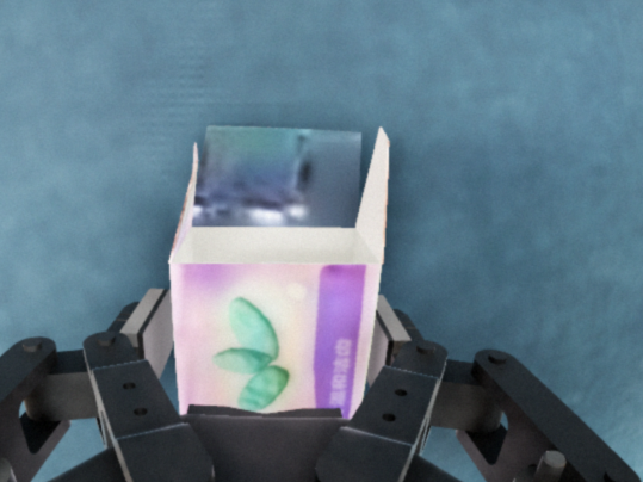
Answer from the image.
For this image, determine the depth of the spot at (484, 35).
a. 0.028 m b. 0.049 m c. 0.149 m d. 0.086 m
c.
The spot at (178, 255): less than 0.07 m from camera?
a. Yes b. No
b.
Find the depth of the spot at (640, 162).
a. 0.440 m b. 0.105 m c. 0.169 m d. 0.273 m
c.
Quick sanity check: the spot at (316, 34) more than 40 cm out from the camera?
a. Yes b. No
b.
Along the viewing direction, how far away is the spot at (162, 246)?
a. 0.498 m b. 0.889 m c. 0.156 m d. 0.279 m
c.
